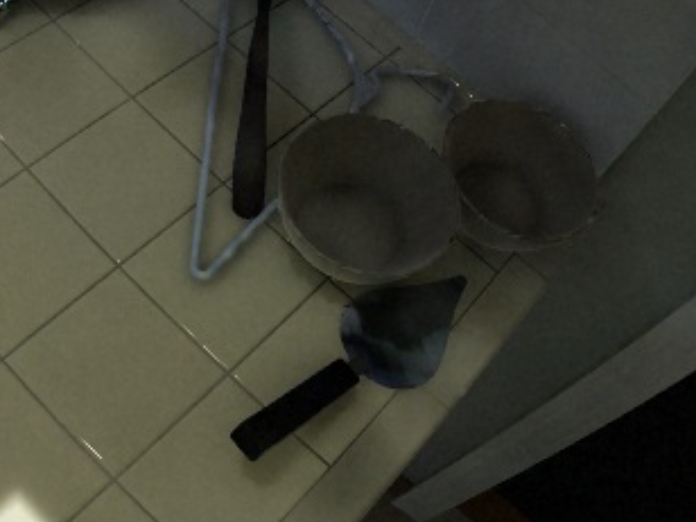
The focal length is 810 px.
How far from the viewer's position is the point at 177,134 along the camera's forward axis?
647 mm

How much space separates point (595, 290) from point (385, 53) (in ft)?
1.079

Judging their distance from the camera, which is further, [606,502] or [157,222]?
[606,502]

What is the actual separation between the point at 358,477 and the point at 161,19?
43.3 cm

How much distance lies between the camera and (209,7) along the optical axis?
72.1cm

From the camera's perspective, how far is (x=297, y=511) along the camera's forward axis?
21.04 inches

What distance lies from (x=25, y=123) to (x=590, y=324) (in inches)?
23.90

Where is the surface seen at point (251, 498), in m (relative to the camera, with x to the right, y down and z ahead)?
(-0.064, 0.161, 0.530)

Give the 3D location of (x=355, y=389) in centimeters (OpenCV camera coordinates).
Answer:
(0.5, 9.4, 58.8)

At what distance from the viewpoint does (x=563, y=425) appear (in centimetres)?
98.6

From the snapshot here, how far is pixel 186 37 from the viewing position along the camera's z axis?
0.697 m

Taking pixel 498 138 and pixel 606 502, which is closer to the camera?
pixel 498 138

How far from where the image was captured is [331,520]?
537 millimetres

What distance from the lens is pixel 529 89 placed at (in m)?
0.710

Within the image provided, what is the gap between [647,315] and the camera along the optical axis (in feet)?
2.612

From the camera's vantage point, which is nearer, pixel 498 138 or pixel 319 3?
pixel 498 138

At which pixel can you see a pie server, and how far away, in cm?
(396, 322), 62.1 cm

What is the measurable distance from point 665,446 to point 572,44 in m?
1.323
